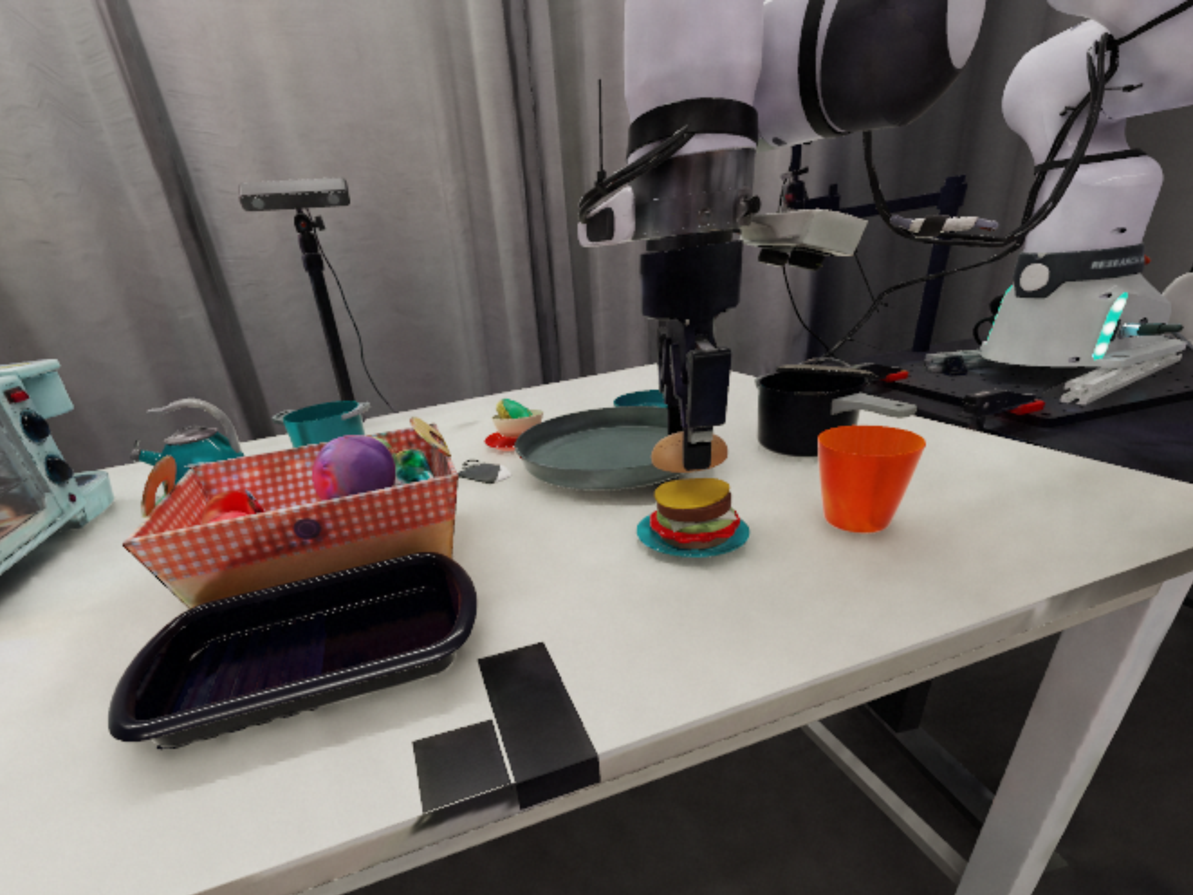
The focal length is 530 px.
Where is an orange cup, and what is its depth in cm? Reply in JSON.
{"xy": [867, 462], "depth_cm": 43.1}
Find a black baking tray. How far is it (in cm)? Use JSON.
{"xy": [412, 623], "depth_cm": 43.1}
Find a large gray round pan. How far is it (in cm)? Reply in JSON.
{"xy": [573, 461], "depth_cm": 69.7}
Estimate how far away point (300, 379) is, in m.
1.486
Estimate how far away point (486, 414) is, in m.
0.994
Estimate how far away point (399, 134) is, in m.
1.350
